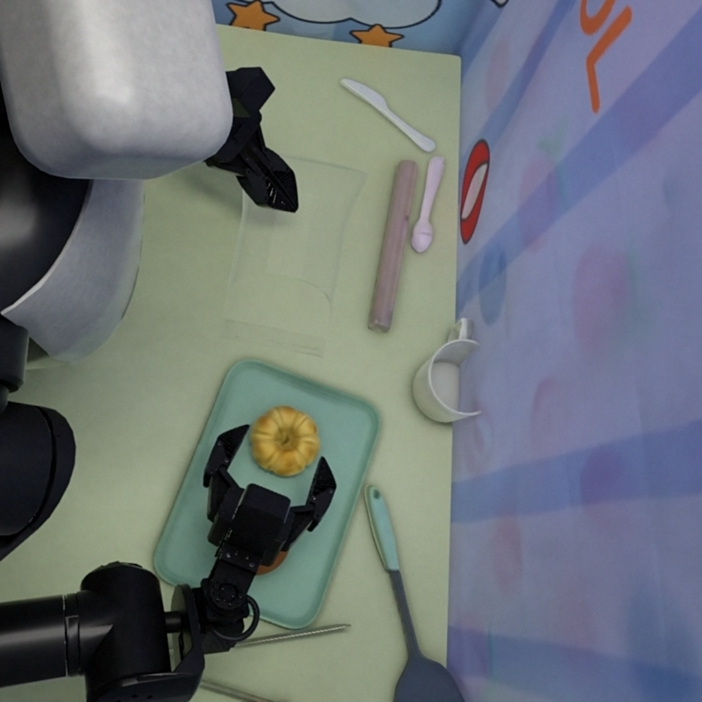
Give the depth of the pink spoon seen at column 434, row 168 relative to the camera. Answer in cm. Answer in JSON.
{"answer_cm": 122}

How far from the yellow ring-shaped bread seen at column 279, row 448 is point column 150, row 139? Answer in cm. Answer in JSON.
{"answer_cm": 68}

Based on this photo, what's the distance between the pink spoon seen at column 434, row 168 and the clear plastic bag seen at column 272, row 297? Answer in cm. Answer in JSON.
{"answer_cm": 31}

